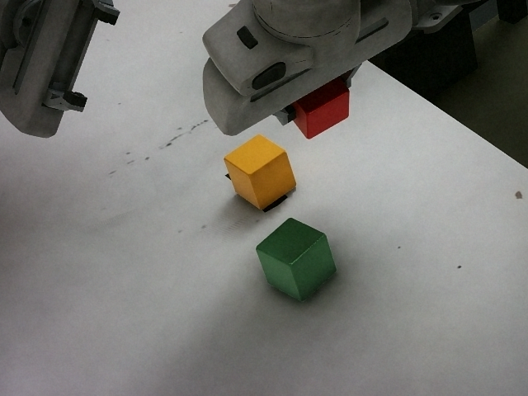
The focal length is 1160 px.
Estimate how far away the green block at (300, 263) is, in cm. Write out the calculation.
Physical size ≈ 6.5 cm
Endpoints: (272, 232), (321, 285)
Size in pixels = √((321 - 272)² + (285 - 232)²) = 72 px
Distance from the camera = focal length · physical size / size in pixels = 1160 · 6.5 / 72 = 104.7 cm
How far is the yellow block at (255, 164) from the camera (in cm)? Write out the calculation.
Physical size ≈ 6.5 cm
Endpoints: (242, 144), (278, 198)
Size in pixels = √((278 - 242)² + (198 - 144)²) = 65 px
Distance from the camera = focal length · physical size / size in pixels = 1160 · 6.5 / 65 = 116.0 cm
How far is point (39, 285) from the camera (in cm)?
114.8
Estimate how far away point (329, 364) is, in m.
0.978
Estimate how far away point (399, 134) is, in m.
1.191
